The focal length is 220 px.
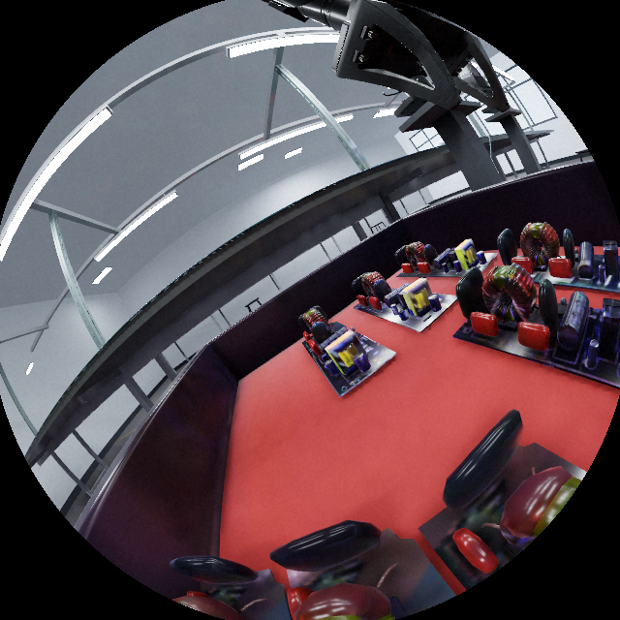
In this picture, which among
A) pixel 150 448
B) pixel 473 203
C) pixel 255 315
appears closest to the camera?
pixel 150 448

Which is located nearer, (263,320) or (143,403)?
(263,320)

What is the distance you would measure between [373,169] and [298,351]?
48.2 cm

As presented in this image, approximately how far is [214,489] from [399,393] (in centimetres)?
17.7

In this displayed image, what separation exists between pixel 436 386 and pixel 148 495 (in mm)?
207

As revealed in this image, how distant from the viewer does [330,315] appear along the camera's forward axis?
404mm

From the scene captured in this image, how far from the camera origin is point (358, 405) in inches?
6.15

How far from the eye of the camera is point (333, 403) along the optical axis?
175 millimetres

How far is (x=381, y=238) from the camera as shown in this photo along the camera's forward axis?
0.410 meters

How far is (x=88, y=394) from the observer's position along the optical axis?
1.574 feet

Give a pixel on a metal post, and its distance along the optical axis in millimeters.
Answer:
(348,146), 836 millimeters

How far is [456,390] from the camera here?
0.111 metres

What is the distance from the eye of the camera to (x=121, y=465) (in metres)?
0.079

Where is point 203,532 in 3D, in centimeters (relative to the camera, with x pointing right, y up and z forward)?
(-7.6, -16.0, 8.7)

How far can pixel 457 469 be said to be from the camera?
0.045 metres

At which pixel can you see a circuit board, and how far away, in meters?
(340, 349), 0.192 meters

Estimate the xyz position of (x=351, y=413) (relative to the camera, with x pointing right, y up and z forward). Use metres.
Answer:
(0.031, -0.078, 0.153)

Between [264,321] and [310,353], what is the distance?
0.131 metres

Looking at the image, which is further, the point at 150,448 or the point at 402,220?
the point at 402,220
